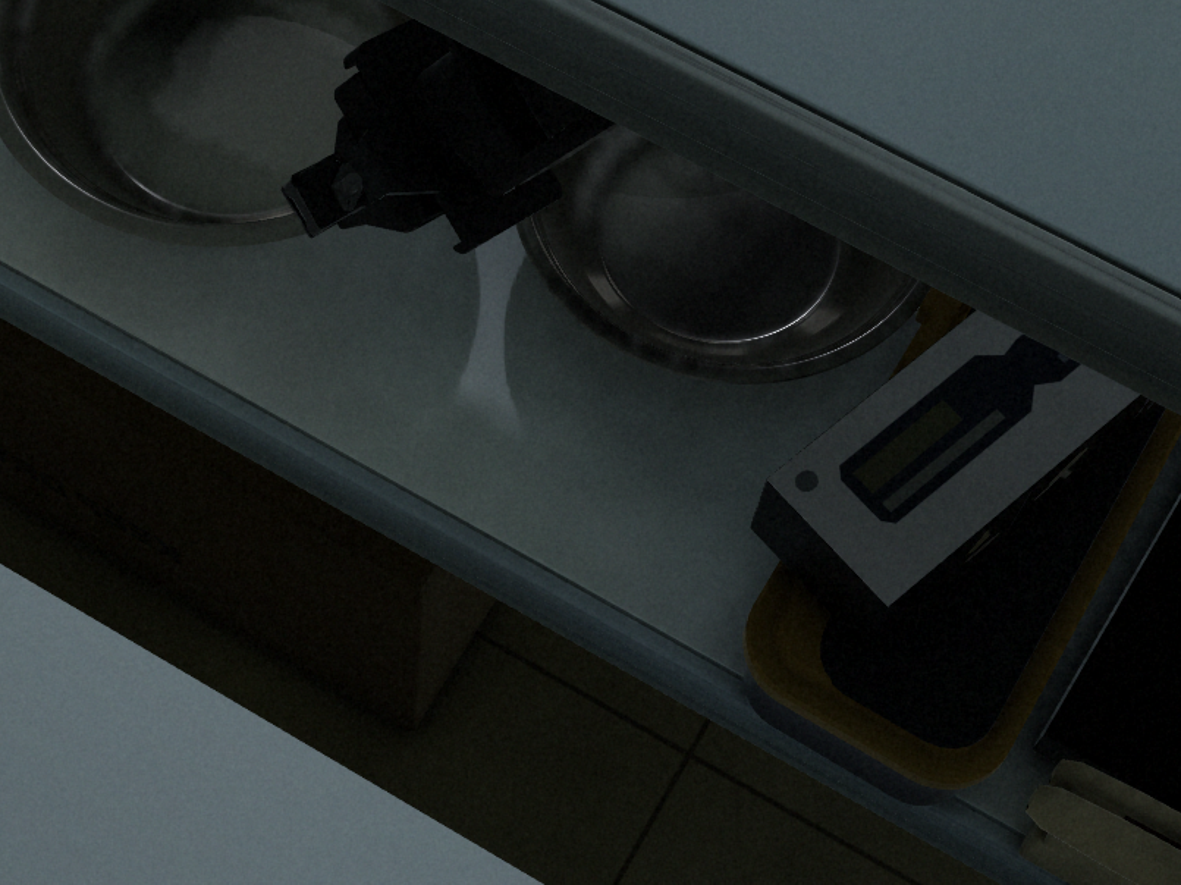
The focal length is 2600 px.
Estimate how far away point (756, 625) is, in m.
1.149
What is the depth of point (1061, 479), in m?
1.156
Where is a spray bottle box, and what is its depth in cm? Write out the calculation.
Location: (883, 499)
Endpoints: (884, 383), (1009, 531)
Size in the image = √((1009 − 884)² + (531 − 383)²) = 194 px
Actual size ≈ 8.8 cm
Depth = focal length × actual size ÷ size in the image = 2600 × 8.8 ÷ 194 = 117.9 cm
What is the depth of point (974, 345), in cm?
114.1
